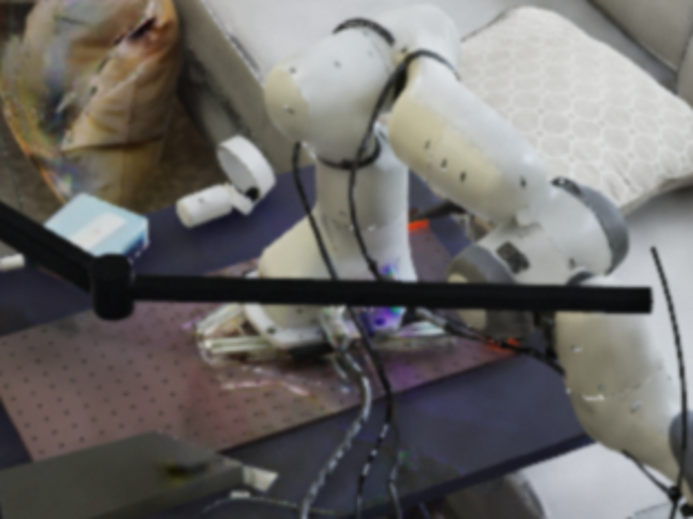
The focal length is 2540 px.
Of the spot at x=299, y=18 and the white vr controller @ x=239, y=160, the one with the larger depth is the spot at x=299, y=18.
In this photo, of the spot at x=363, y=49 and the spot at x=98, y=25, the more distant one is the spot at x=98, y=25.
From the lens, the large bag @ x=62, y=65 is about 4.37 m away.
